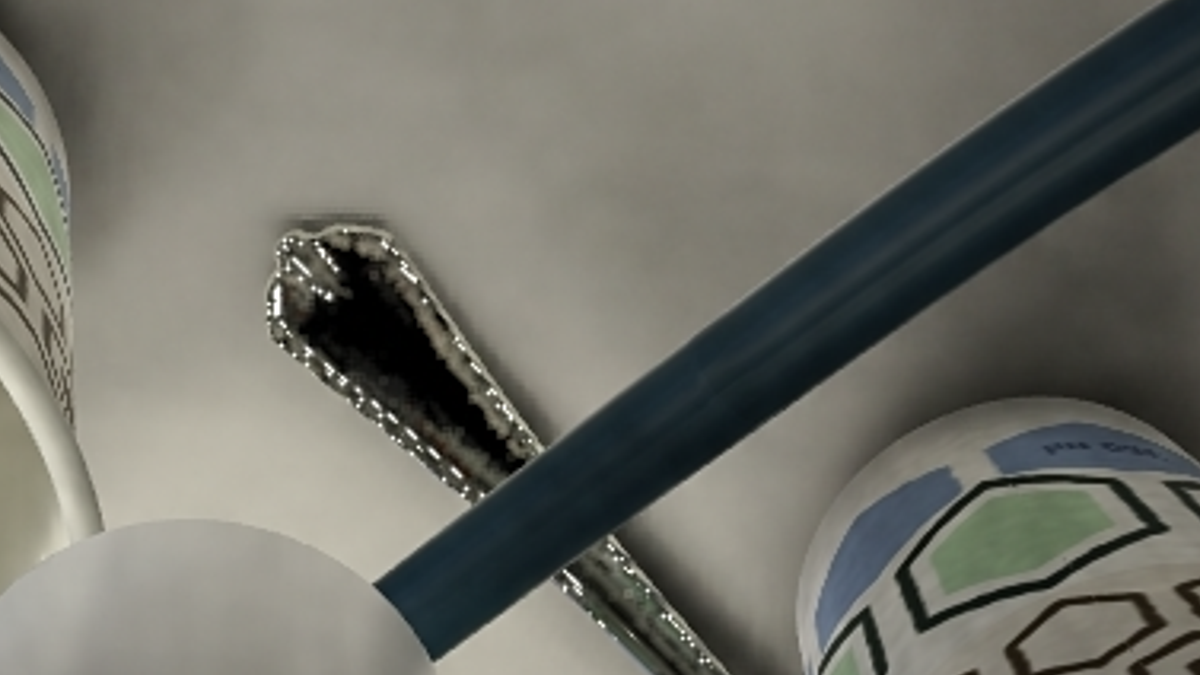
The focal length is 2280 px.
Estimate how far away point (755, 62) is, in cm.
29.2
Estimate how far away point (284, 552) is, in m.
0.15
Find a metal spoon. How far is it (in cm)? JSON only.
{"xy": [469, 444], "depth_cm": 30.6}
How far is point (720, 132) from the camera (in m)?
0.29
